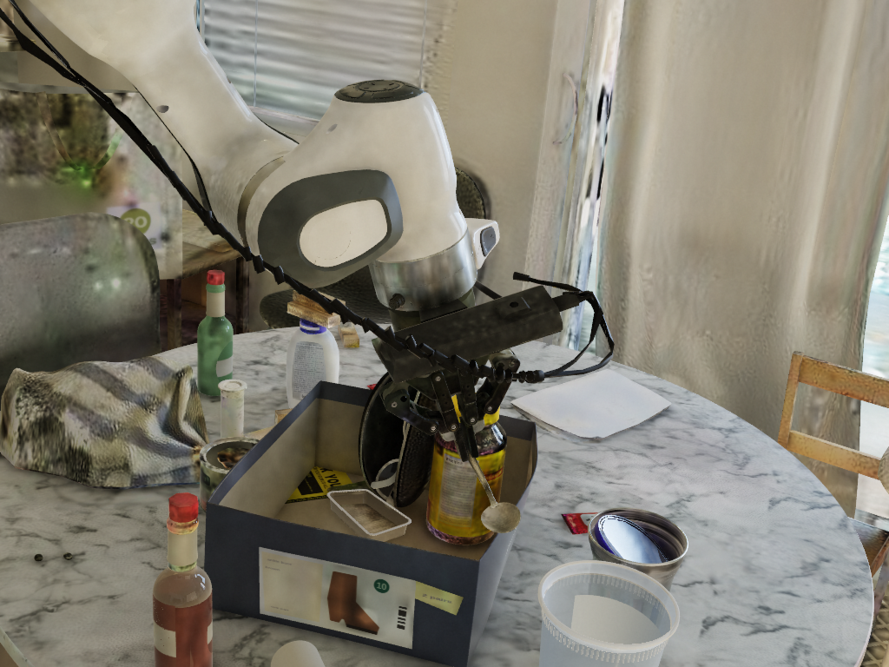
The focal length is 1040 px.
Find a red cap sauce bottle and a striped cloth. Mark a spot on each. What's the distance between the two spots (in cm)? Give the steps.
Red cap sauce bottle: pixel (180, 640), depth ≈ 89.3 cm
Striped cloth: pixel (81, 427), depth ≈ 120.8 cm
Gap across the image ≈ 24.8 cm
Depth gap = 120.8 - 89.3 = 31.5 cm
Straight-line distance = √(gap across the image² + depth gap²) = √(24.8² + 31.5²) = 40.1 cm
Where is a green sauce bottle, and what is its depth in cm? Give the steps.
Position in the image: (209, 345)
Edge pixels: (215, 284), (215, 395)
Apparent span = 395 - 284 = 111 px
Actual span ≈ 15.9 cm
Distance = focal length × actual span / apparent span = 1040 × 15.9 / 111 = 149.0 cm
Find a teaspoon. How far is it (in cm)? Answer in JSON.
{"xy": [510, 518], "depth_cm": 90.4}
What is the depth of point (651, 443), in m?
1.445
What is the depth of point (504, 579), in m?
1.112
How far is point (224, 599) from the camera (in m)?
1.015
